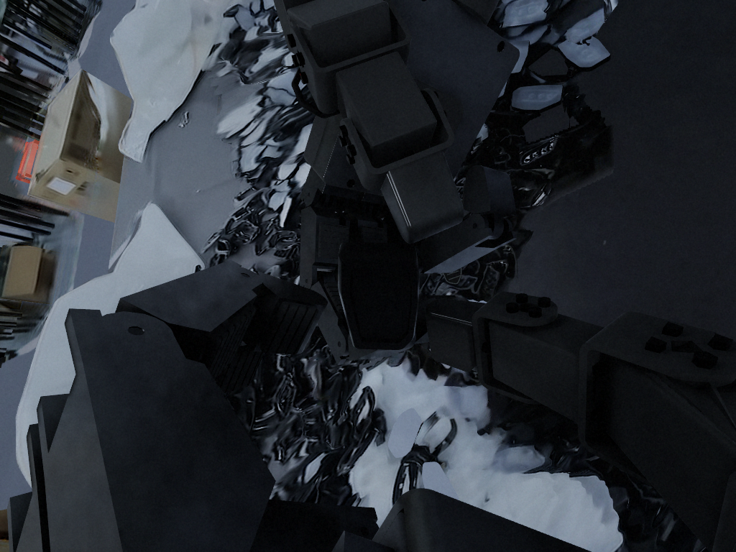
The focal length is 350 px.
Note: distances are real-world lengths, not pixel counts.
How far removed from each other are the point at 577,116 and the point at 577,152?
0.172 feet

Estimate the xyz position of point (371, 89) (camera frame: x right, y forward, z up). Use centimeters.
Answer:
(0.1, 11.8, 6.2)

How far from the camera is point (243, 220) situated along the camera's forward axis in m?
0.669

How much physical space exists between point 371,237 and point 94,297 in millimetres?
732

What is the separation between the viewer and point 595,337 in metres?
0.091

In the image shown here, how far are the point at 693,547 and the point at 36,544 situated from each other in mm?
394

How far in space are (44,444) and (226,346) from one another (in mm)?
38

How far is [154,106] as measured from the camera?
95.1cm

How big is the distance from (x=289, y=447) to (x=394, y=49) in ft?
1.668

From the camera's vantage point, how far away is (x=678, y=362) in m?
0.077

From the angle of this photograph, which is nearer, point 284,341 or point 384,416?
point 284,341

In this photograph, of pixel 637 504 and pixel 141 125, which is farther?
pixel 141 125

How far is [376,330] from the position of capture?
0.146 m

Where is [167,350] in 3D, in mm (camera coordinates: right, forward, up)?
(-39, 69, -15)

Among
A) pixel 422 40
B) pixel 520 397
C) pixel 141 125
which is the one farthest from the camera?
pixel 141 125

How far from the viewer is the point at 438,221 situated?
0.119 meters

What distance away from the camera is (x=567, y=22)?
0.427 metres

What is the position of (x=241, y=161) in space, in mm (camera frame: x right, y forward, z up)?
(-251, 697, 227)

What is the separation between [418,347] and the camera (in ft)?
1.377

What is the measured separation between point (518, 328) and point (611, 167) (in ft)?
1.136

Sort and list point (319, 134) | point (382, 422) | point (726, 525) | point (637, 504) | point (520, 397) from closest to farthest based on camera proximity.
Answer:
point (726, 525), point (520, 397), point (319, 134), point (637, 504), point (382, 422)

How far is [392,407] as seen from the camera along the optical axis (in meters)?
0.420

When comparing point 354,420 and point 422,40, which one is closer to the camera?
point 422,40
